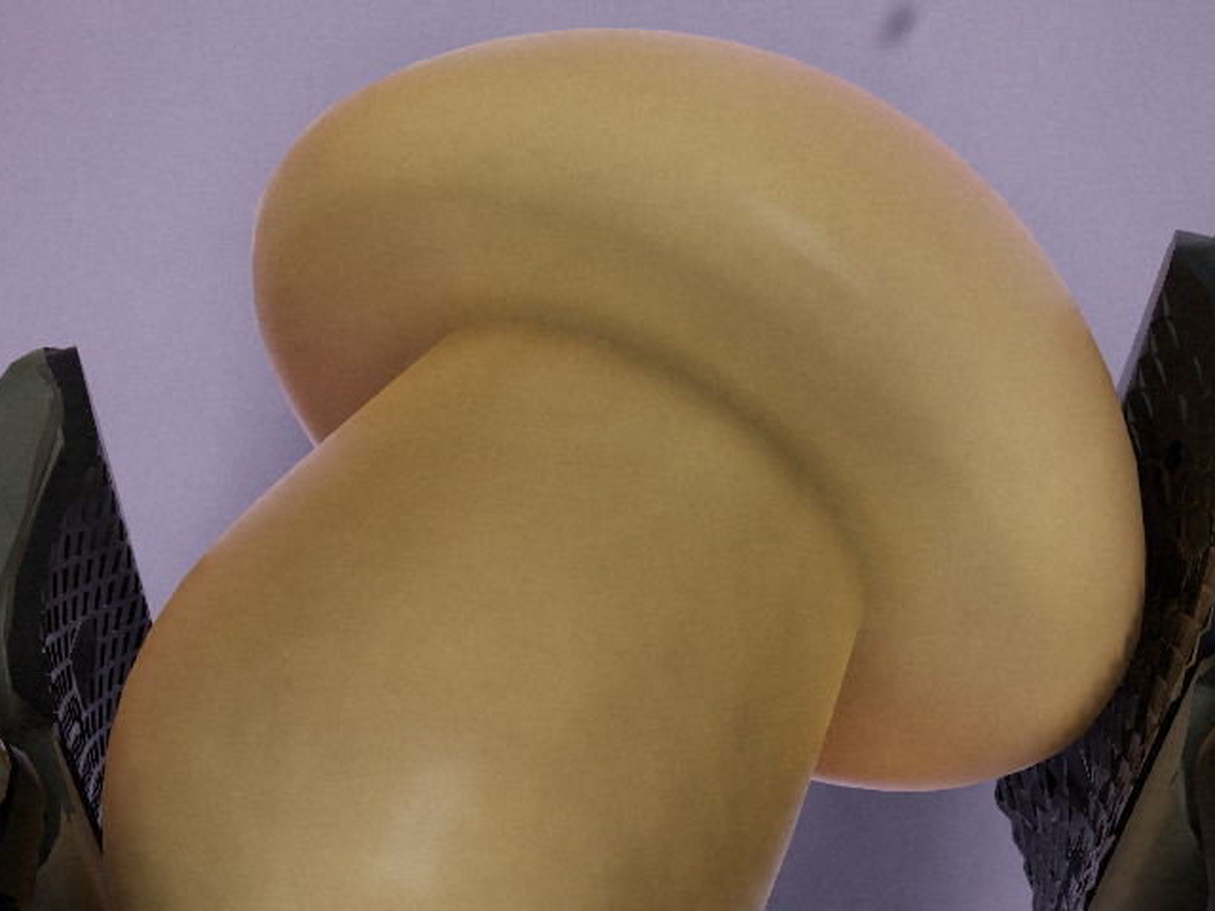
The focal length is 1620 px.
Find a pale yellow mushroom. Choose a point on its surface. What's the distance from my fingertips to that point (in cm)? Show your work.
Where the fingertips would meet: pixel (594, 350), depth ≈ 13.4 cm
Pale yellow mushroom: pixel (707, 532), depth ≈ 9.3 cm
Forward = object depth − fingertip depth = 9.3 − 13.4 = -4.1 cm
Right of the fingertips ≈ 0.4 cm
Down from the fingertips ≈ 1.3 cm
Total distance = √(forward² + right² + down²) = √((-4.1)² + 0.4² + 1.3²) = 4.3 cm
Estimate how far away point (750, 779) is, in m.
0.091
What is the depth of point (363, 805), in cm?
8.3
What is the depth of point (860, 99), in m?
0.097
